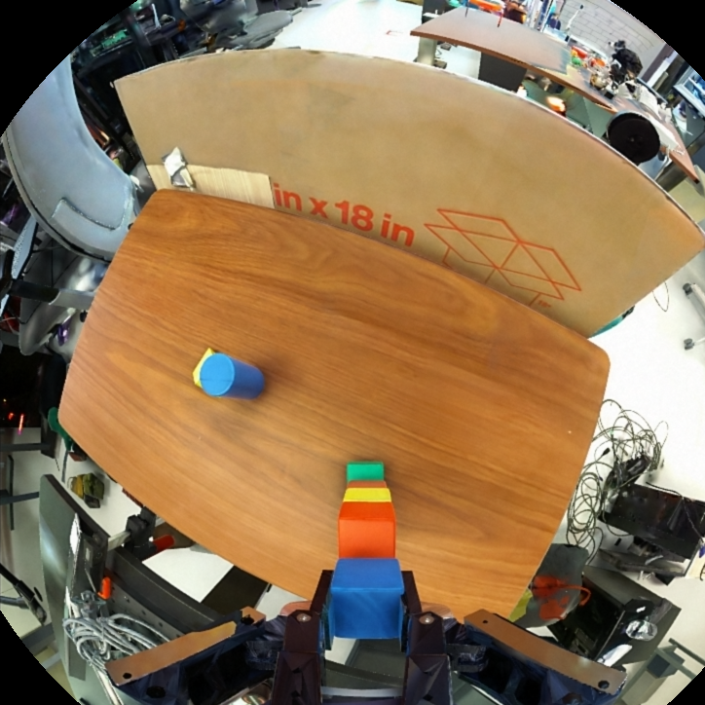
the blue cylinder block at column 222, row 377 left or right of hand: left
gripper move toward the crumpled wad at column 172, row 159: left 23.9 centimetres, up 37.3 centimetres and forward 7.6 centimetres
depth reading for the blue cylinder block at column 222, row 377: 19.1 centimetres
